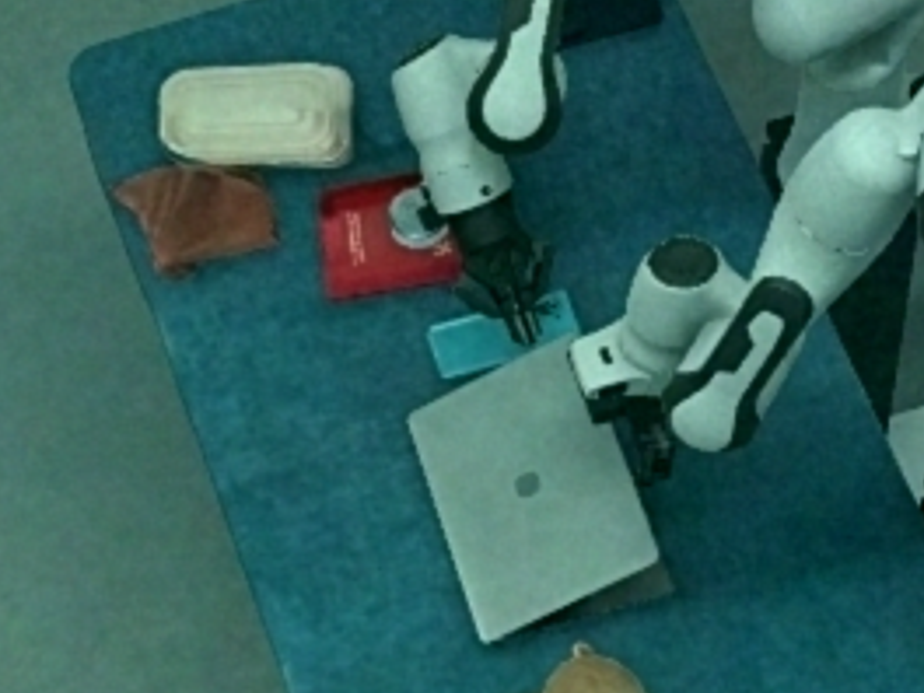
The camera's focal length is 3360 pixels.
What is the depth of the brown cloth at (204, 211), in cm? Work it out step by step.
True size ~ 15.6 cm
Edges: (144, 233), (269, 188)
Size in the image = sqrt((269 - 144)**2 + (233 - 188)**2) = 133 px
Depth = focal length * true size / size in the image = 3360 * 15.6 / 133 = 394.1 cm
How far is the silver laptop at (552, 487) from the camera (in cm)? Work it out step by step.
True size ~ 21.2 cm
Edges: (445, 526), (626, 461)
Size in the image = sqrt((626 - 445)**2 + (526 - 461)**2) = 192 px
Depth = focal length * true size / size in the image = 3360 * 21.2 / 192 = 371.0 cm
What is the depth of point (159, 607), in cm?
451.8
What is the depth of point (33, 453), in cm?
464.9
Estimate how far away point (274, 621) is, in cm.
366.4
